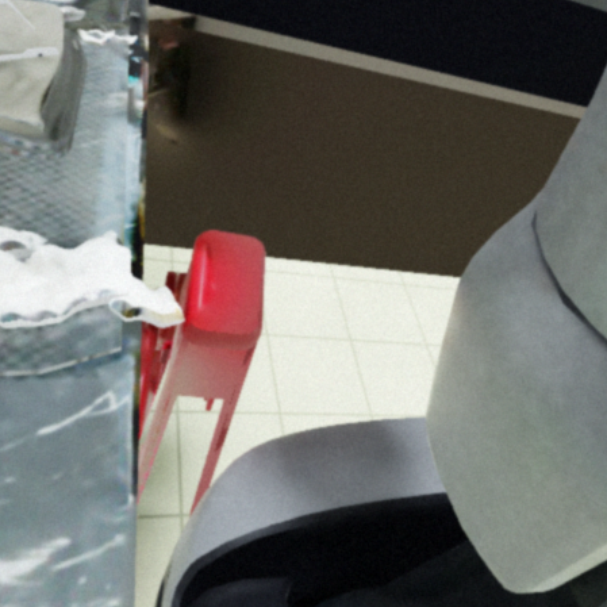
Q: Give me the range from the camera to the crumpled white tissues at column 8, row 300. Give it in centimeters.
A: It's 29.1 cm away.
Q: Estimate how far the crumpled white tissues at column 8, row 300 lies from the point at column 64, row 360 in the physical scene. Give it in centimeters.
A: Close to 3.5 cm.
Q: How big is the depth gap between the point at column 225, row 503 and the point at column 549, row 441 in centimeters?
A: Depth difference is 51.3 cm.
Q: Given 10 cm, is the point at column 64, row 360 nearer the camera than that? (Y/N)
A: N
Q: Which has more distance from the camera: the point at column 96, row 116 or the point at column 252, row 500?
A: The point at column 252, row 500, it's more distant.
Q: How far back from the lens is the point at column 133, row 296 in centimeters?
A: 31.9 cm, roughly.
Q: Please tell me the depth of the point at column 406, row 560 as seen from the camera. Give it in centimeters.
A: Its depth is about 95.1 cm.
